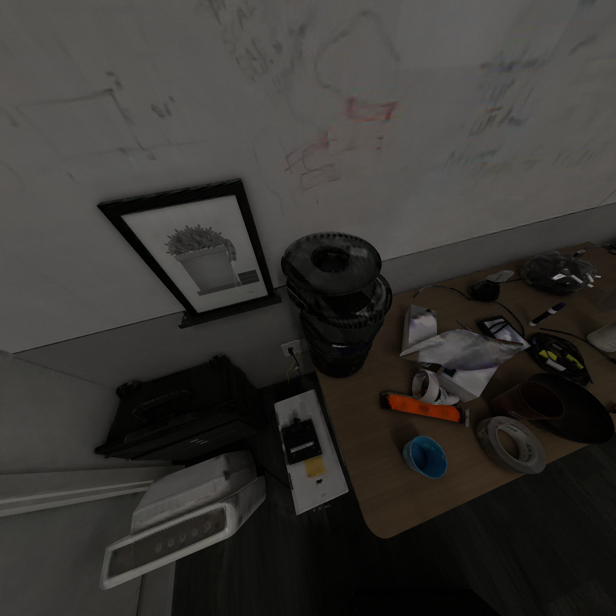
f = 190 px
[request] Depth estimate for the hard case at column 224, row 418, please.
[reply] ~77.8 cm
[request] depth check: the air purifier at column 224, row 494 vs the brown cup at column 541, row 396, which is farther
[reply] The air purifier
[request] For my depth test, please say which of the computer at column 318, row 483 and the filament spool at column 324, row 278 is the farther object.
[reply] The computer
[request] Distance from camera: which is greater, the surface at column 363, row 432 or the surface at column 509, row 319?
[reply] The surface at column 509, row 319
